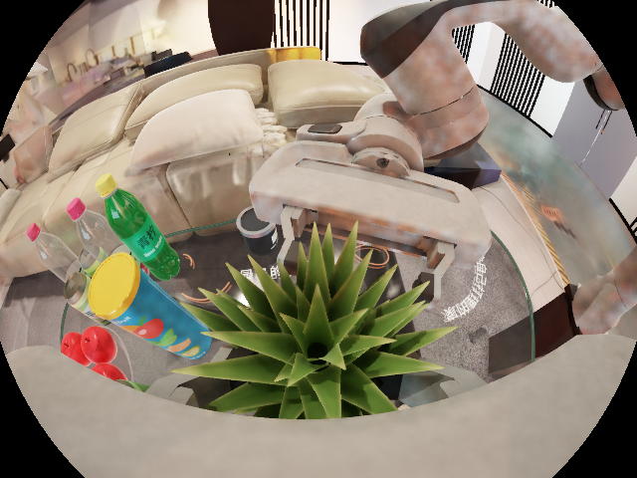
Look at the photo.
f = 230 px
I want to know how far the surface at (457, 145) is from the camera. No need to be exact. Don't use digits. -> twenty-one centimetres
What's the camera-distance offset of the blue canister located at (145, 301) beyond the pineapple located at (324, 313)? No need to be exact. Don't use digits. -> twelve centimetres
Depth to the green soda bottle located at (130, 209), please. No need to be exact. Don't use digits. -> twenty-five centimetres
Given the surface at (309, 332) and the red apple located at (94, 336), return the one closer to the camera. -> the surface at (309, 332)
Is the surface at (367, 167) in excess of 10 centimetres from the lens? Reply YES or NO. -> YES
